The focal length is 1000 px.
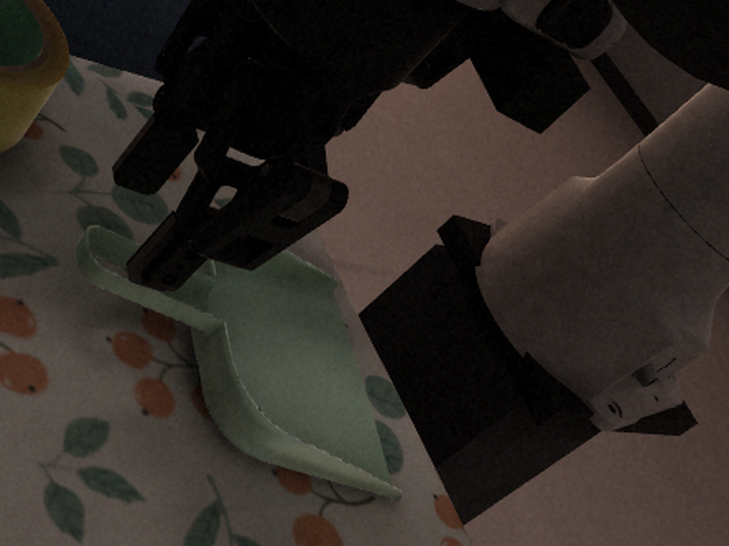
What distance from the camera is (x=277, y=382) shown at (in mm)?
512

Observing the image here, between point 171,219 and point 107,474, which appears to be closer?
point 171,219

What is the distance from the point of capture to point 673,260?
0.648 metres

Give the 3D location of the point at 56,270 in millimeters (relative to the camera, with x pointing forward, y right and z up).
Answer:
(459, -143, 1)

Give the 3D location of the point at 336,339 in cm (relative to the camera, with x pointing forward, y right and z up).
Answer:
(57.0, -1.6, -3.8)

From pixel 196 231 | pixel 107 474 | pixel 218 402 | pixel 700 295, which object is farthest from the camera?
pixel 700 295

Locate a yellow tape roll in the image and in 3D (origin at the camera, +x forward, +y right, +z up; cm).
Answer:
(2, 33), at (50.0, -18.4, 12.2)

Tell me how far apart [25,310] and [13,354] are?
26mm

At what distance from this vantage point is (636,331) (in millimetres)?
672

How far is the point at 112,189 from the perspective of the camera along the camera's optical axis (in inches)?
20.63

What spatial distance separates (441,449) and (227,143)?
406 millimetres

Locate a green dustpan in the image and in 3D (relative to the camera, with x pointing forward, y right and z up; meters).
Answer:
(280, 354), at (0.528, -0.045, -0.043)

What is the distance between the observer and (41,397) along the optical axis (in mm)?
409

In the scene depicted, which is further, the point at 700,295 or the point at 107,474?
the point at 700,295

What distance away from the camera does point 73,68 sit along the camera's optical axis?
56.9 cm

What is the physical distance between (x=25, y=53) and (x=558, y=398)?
400 mm

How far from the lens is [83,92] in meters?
0.560

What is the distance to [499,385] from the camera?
0.688 m

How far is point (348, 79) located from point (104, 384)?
0.186 meters
